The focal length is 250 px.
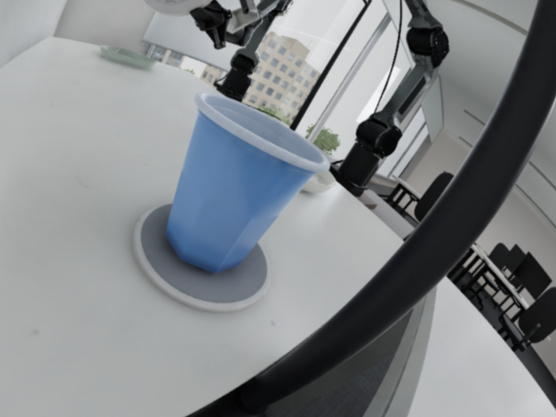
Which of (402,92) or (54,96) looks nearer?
(54,96)

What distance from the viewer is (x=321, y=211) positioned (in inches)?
11.93

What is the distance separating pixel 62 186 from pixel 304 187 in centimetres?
26.6

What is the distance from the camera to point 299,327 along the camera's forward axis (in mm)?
129

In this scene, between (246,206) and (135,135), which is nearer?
(246,206)

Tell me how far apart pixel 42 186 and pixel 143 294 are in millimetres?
95

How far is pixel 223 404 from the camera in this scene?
0.406 feet

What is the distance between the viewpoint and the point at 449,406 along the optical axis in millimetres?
109

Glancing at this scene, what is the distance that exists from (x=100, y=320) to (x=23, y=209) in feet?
0.253

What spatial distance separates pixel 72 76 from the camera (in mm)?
242

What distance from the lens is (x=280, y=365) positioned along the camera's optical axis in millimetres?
99

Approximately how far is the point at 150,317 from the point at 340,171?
0.528 m

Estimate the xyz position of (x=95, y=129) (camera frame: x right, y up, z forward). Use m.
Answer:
(-0.169, 0.073, 0.176)

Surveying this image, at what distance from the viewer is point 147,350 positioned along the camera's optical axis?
0.248 feet

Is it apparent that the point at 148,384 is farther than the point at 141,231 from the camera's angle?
No

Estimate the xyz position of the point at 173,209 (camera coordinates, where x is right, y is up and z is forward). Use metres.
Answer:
(-0.053, 0.000, 0.116)

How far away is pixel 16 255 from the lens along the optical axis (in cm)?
6.3
